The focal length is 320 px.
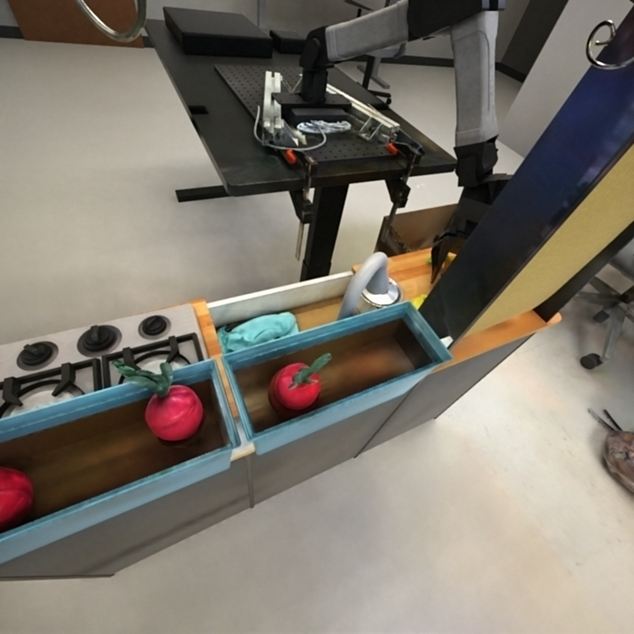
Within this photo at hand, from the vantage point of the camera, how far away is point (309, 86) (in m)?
0.761

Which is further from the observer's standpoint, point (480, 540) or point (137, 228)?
point (137, 228)

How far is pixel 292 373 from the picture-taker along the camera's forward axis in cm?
34.1

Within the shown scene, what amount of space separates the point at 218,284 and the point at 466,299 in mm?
1134

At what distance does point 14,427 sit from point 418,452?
1046 millimetres

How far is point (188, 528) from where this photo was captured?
2.391ft

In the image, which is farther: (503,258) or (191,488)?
(191,488)

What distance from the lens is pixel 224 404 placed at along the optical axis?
1.062 feet

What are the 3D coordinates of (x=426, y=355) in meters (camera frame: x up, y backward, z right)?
(-0.051, -0.422, 0.145)

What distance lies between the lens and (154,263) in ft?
4.609

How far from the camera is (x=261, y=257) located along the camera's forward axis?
1529mm

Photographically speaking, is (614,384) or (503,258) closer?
(503,258)

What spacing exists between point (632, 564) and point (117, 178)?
2644mm

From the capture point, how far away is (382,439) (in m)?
0.977

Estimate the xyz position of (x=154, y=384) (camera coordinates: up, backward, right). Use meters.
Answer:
(-0.058, -0.273, -0.139)

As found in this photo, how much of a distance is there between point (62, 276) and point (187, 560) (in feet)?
3.773

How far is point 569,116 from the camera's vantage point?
0.969 ft
